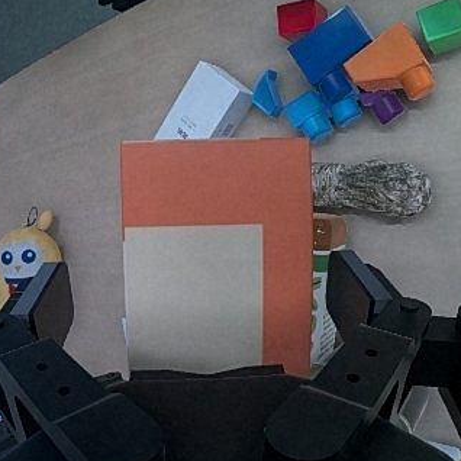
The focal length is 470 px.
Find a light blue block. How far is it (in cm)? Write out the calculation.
Location: (305, 109)
Opposite edges: (298, 96), (325, 137)
Apparent size = sqrt((325 - 298)**2 + (137 - 96)**2) = 49 px
Actual size ~ 4.3 cm
Distance from the camera = focal length * actual size / apparent size = 470 * 4.3 / 49 = 41.2 cm
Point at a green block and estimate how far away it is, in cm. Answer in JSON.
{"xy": [451, 19], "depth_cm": 28.6}
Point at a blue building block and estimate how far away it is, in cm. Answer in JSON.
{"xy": [341, 34], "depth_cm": 34.7}
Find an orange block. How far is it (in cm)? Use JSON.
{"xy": [386, 61], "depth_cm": 32.5}
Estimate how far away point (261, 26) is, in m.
0.439
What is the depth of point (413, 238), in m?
0.357
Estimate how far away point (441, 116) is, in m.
0.334
